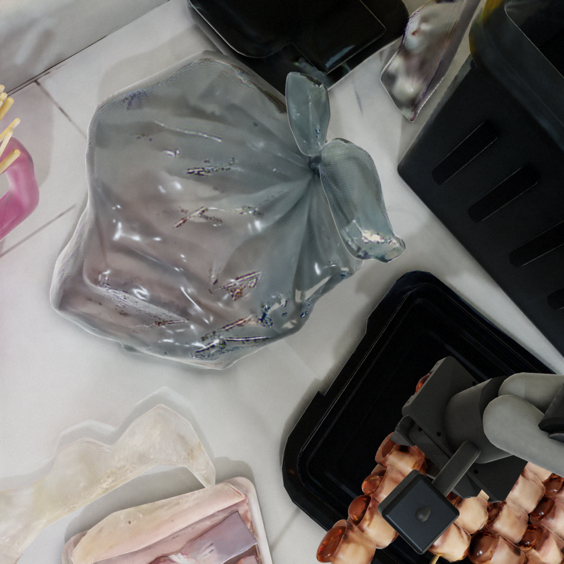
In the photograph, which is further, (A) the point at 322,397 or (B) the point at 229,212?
(A) the point at 322,397

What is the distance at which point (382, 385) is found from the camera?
2.550 ft

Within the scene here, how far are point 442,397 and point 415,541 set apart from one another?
113 mm

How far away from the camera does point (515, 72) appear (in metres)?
0.62

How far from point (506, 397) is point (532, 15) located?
46.0 cm

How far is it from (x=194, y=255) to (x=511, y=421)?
0.957ft

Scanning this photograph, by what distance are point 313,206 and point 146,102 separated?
0.17m

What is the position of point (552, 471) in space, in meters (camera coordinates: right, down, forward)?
(0.176, 0.124, 0.491)

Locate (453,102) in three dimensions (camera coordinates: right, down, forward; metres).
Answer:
(0.170, -0.178, 0.746)

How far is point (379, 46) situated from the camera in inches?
34.89

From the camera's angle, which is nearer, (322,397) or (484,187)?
(322,397)

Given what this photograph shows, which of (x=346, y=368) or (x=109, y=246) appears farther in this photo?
(x=346, y=368)

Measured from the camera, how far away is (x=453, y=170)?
80.5cm

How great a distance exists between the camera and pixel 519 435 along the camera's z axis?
19.97 inches

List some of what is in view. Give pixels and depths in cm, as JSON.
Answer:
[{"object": "translucent plastic wrap", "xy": [168, 431], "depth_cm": 66.4}]

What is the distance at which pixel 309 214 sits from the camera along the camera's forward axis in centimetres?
65.0

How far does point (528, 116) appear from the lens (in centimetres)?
64.2

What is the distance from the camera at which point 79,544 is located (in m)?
0.61
